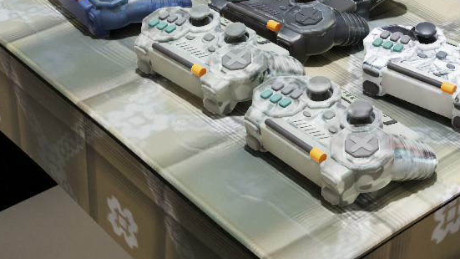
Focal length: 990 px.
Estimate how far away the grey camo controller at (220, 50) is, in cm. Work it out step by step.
True size ≈ 7.5 cm
Edge pixels: (195, 95), (238, 22)
Size in pixels = √((238 − 195)² + (95 − 22)²) = 85 px
Depth = focal length × true size ÷ size in pixels = 990 × 7.5 ÷ 85 = 87.4 cm
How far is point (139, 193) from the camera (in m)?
0.847
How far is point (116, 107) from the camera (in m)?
0.871
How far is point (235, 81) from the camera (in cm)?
84.3
